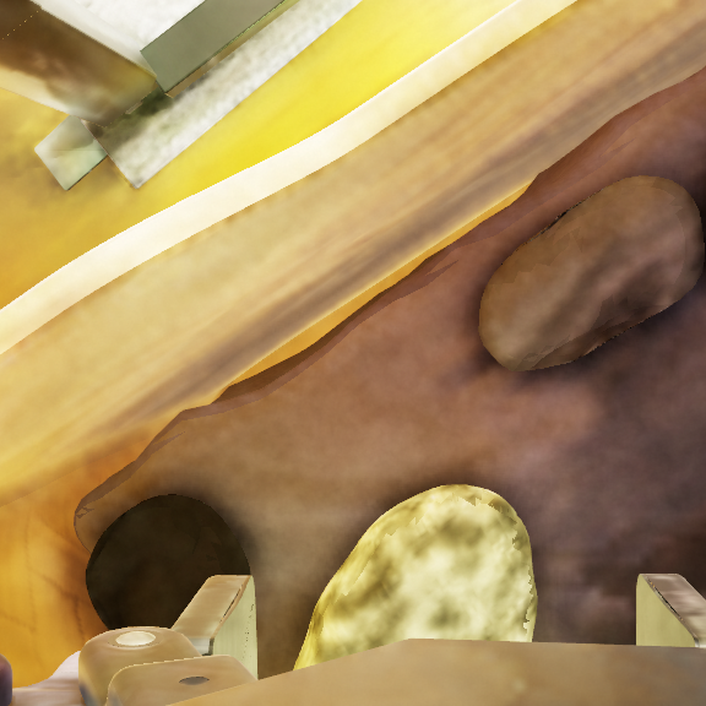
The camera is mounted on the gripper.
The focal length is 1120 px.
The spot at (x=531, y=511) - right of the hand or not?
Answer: yes
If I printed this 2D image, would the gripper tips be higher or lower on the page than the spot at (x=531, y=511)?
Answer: lower
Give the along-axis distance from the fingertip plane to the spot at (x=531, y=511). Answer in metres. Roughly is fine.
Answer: around 0.07 m
